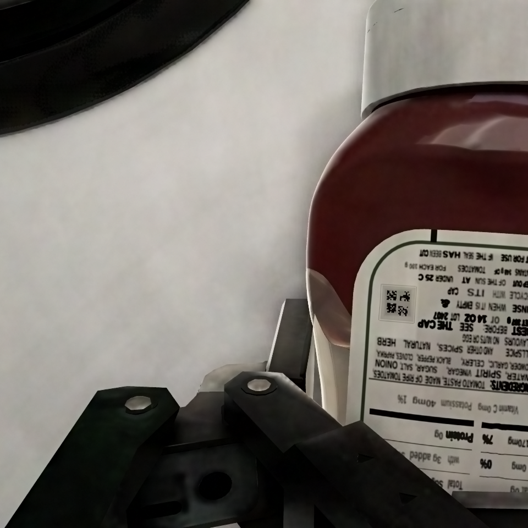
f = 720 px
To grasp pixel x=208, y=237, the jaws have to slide left.
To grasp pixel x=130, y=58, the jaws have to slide left.
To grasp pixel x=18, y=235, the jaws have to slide left.
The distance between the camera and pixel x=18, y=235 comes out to 0.179 m.
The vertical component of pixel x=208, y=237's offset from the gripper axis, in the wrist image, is 0.016 m up.
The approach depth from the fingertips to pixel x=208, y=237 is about 0.016 m.
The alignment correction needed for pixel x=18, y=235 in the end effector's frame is 0.110 m left and 0.017 m up.
